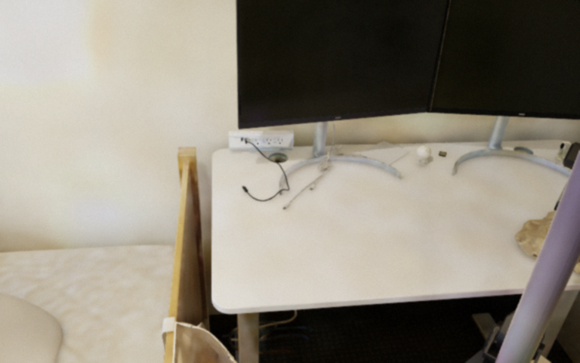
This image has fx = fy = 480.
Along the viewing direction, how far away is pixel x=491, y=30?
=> 1.41 meters
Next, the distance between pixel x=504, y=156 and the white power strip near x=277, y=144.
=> 0.81 meters
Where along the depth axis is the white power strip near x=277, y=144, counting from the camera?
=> 1.66 meters
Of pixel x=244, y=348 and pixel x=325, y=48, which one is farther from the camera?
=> pixel x=244, y=348
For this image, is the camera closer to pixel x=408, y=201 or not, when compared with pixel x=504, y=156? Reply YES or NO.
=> YES
